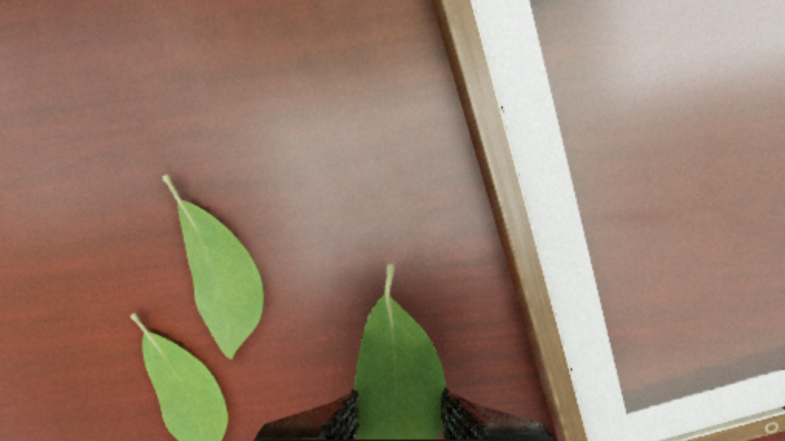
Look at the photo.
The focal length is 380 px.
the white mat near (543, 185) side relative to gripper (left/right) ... Right
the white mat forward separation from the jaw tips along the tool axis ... 2.5 centimetres
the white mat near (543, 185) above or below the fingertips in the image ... Above
